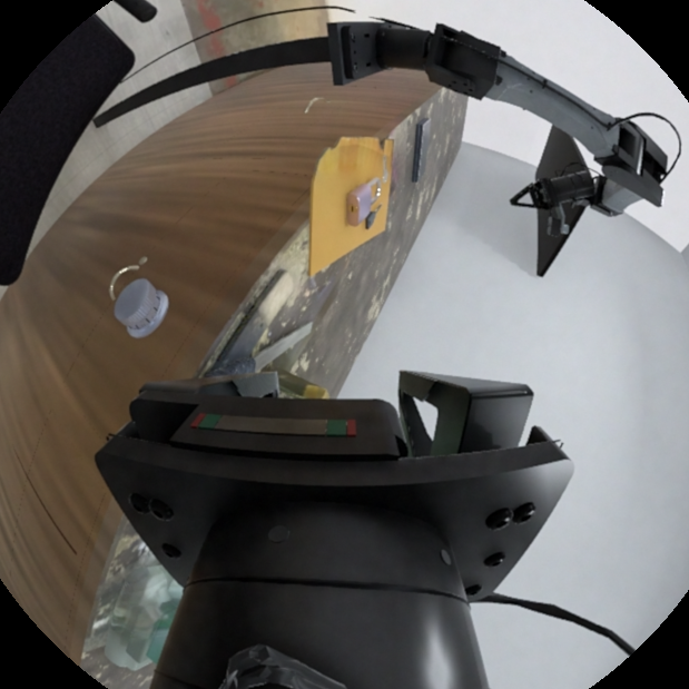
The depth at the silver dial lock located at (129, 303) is 0.242 metres.
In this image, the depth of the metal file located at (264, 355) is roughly 0.313 metres.
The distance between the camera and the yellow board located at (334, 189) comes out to 0.330 metres.
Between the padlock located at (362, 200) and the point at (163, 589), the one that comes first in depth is the point at (163, 589).
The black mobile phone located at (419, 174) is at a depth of 0.632 metres.
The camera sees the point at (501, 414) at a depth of 0.067 metres.
